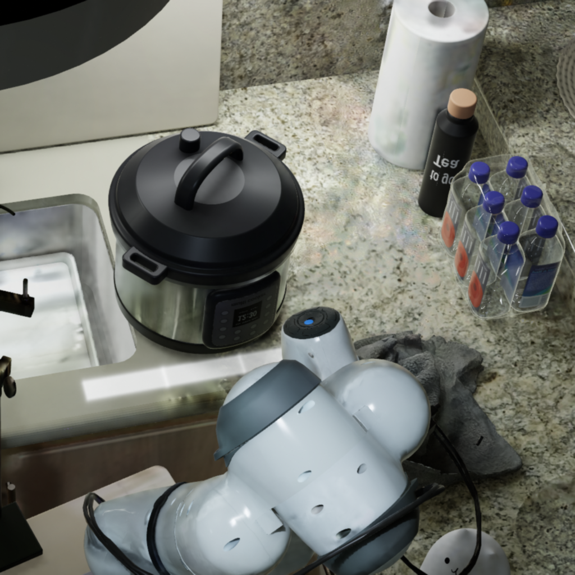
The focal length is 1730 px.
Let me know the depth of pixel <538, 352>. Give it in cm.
263

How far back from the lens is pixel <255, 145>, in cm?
252

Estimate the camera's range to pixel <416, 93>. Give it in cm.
273

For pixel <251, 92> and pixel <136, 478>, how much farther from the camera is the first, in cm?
57

